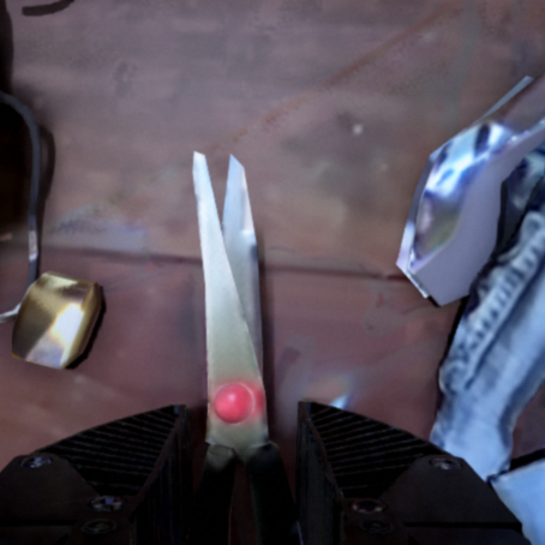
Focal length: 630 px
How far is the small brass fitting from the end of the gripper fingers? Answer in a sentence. It's 9.1 cm.
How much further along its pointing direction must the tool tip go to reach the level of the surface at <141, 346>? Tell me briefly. 7.1 cm ahead.
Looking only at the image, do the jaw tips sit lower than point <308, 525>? No.
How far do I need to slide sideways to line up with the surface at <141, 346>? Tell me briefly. From here, 3.8 cm to the left.
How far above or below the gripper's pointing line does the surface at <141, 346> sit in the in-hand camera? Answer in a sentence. Moving 1.7 cm up aligns it.
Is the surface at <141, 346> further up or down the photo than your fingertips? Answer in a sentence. In the photo, the surface at <141, 346> appears further up.
